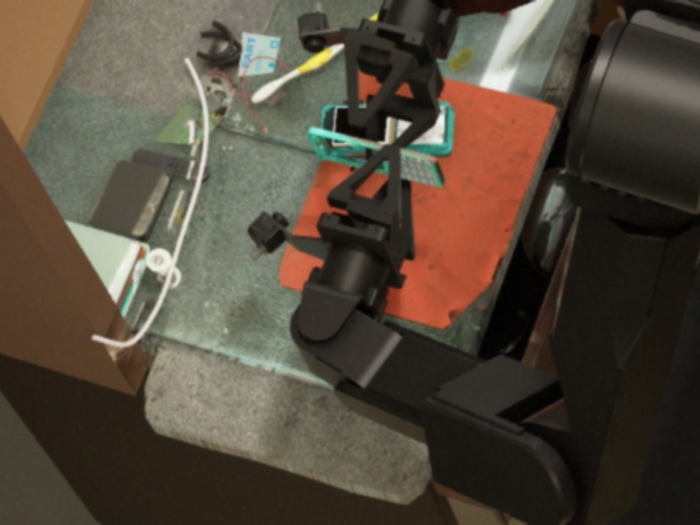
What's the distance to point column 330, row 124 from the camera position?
3.06 meters.
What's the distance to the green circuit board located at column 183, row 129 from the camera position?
3.11 meters.
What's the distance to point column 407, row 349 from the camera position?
2.75 meters.
